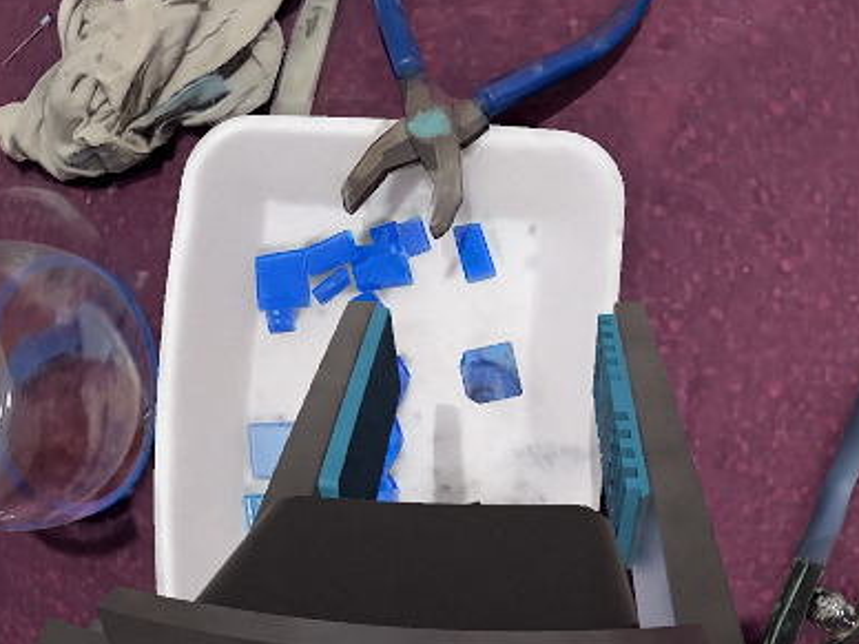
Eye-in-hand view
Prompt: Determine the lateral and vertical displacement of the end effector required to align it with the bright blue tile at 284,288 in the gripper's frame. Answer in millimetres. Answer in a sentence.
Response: It's 80 millimetres left and 37 millimetres down in the gripper's frame.

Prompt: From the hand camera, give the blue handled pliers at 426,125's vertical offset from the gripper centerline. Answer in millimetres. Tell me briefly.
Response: I'd say 18 millimetres up.

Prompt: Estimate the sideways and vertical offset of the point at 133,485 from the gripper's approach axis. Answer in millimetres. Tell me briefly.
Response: You'd move 152 millimetres left and 105 millimetres down.

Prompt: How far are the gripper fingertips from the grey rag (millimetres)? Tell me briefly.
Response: 186 millimetres in a straight line.

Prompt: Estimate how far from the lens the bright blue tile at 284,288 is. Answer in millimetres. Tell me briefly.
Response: 222 millimetres or so.

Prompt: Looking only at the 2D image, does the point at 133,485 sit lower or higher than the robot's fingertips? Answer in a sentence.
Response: In the 2D image, the point at 133,485 appears lower than the robot's fingertips.

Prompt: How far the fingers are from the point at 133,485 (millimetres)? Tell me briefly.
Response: It's 190 millimetres.

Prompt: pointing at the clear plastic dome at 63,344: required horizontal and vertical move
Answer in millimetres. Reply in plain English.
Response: 144 millimetres left and 28 millimetres down to line up with the clear plastic dome.

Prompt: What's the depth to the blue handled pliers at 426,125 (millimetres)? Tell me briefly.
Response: Roughly 204 millimetres from the viewpoint.

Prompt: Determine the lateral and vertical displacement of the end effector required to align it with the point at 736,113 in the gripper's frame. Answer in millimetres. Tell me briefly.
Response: That's 88 millimetres right and 13 millimetres up.

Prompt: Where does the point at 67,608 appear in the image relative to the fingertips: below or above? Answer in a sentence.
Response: In the image, the point at 67,608 is below the fingertips.

